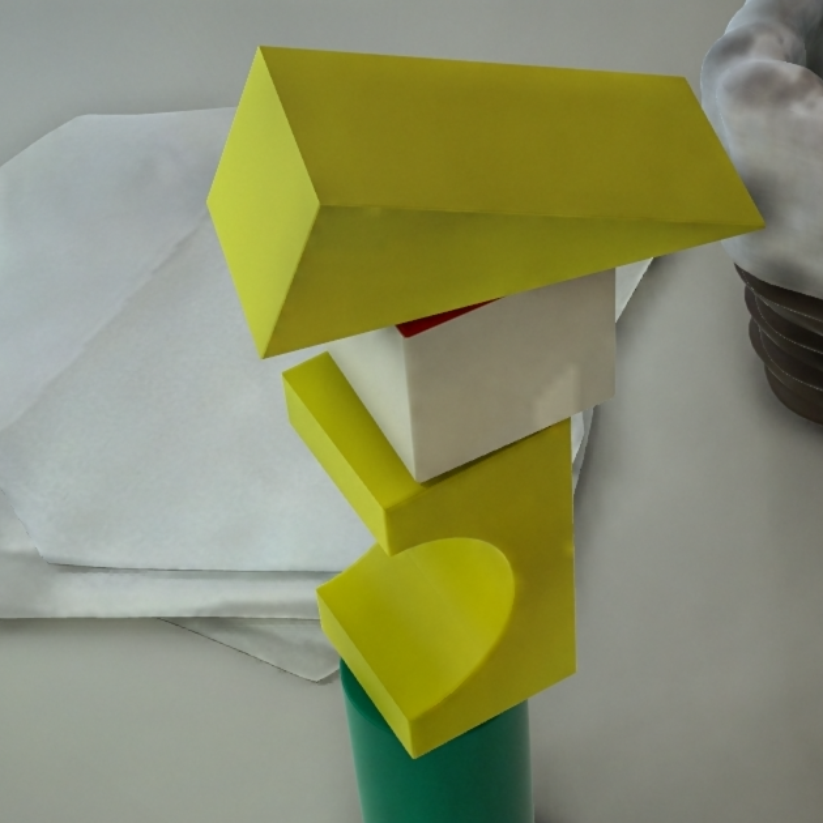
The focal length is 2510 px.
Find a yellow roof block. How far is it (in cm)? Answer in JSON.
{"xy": [423, 226], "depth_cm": 29.2}
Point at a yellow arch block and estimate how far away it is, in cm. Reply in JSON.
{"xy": [443, 612], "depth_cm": 36.9}
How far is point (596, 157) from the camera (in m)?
0.31
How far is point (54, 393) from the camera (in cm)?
49.7
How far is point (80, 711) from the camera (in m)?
0.45
